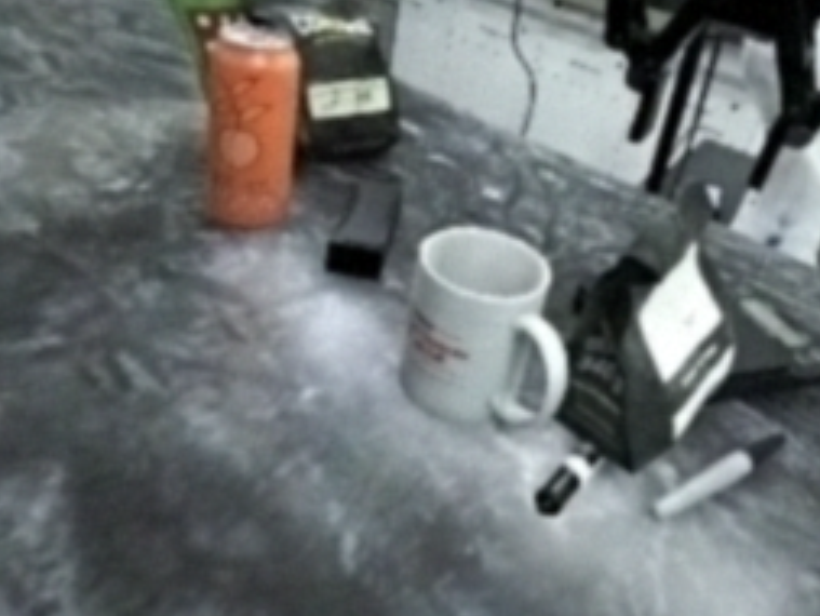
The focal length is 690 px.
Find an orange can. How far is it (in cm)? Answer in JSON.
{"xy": [254, 137], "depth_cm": 53.0}
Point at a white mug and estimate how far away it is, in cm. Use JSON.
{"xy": [448, 338], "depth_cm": 39.8}
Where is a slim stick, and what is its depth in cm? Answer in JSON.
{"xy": [659, 510], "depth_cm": 38.4}
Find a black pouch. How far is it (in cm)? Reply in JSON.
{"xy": [643, 335], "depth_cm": 38.5}
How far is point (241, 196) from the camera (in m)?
0.551
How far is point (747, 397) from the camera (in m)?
0.502
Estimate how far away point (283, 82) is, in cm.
52.3
